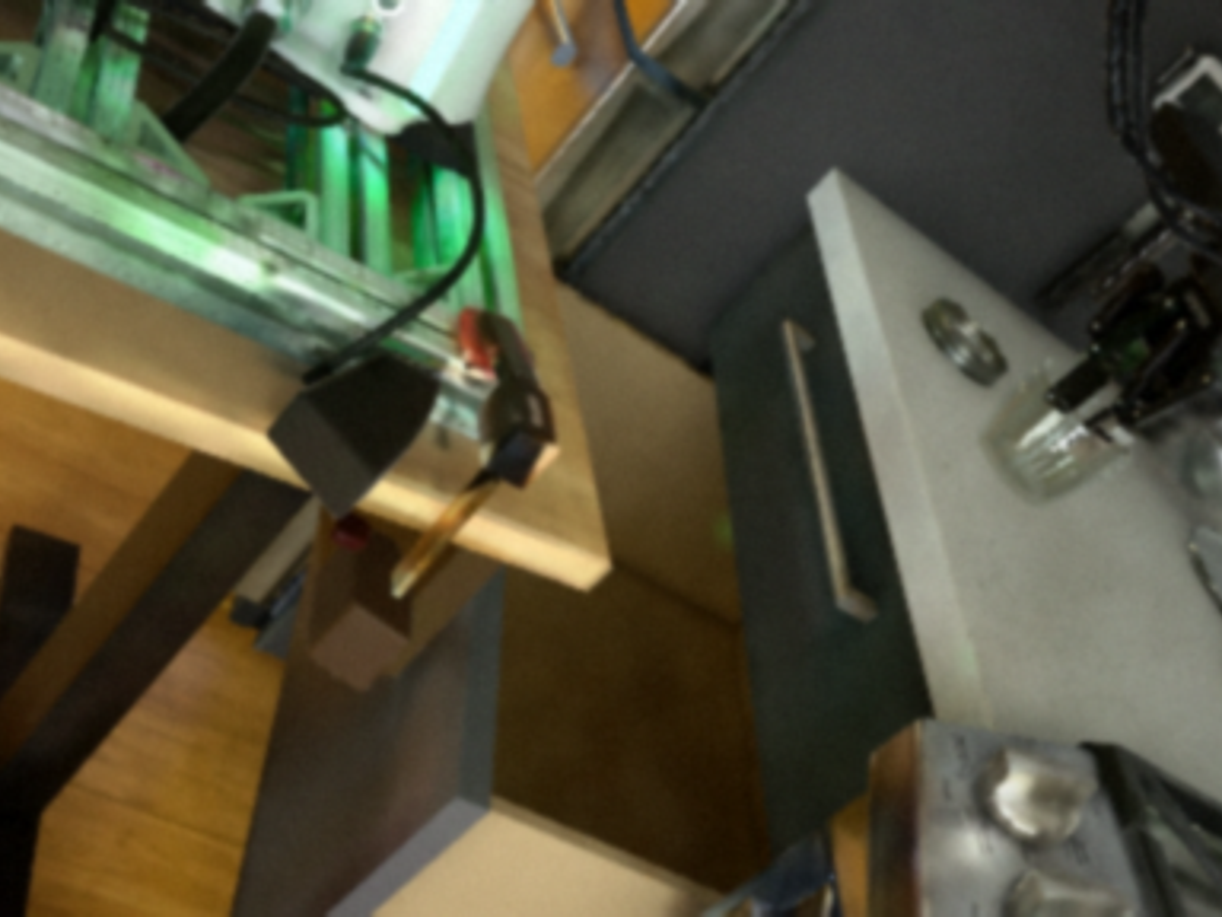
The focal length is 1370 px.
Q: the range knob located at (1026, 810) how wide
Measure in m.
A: roughly 0.054 metres
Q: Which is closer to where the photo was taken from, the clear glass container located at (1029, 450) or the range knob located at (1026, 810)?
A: the range knob
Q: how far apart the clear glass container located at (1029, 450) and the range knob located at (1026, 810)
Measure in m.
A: roughly 0.251 metres
